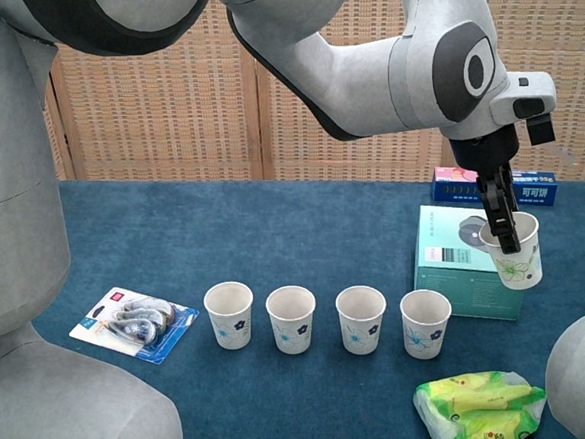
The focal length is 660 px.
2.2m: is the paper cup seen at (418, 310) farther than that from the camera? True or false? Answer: false
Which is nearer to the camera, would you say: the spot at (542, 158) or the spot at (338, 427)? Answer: the spot at (338, 427)
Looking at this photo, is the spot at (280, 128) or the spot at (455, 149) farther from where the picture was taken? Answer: the spot at (280, 128)
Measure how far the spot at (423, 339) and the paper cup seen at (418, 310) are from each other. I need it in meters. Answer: 0.06m
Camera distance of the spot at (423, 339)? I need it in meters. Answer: 0.94m
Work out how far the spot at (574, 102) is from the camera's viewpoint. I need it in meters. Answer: 1.58m
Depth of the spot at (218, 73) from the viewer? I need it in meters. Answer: 1.65m
